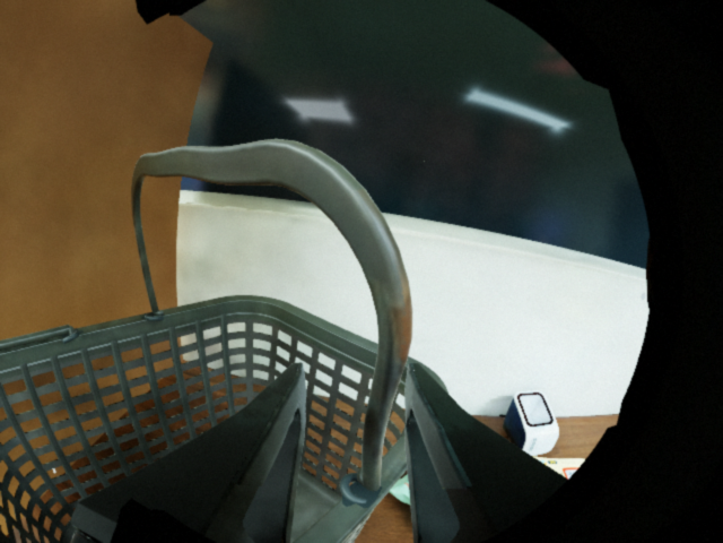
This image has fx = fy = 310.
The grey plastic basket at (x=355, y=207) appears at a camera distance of 9.3 cm.
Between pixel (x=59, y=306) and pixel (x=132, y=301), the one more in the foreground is pixel (x=59, y=306).
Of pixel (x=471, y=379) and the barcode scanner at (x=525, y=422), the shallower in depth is the barcode scanner at (x=525, y=422).
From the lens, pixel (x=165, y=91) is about 40.3 cm away.
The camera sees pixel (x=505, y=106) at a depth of 49.4 cm.
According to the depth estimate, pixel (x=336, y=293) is 56.9 cm from the camera.
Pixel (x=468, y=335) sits 56.8 cm from the camera.
